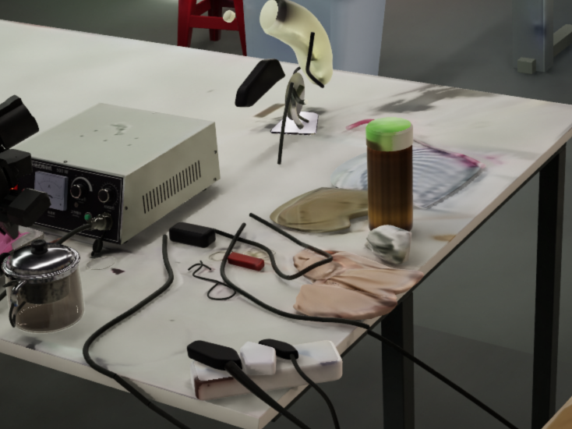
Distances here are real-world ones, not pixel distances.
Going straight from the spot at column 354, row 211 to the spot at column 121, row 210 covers 0.39 meters.
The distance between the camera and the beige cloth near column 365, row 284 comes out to 2.00 meters.
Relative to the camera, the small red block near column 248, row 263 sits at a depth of 2.10 meters.
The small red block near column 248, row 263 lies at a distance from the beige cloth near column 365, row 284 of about 0.21 meters.
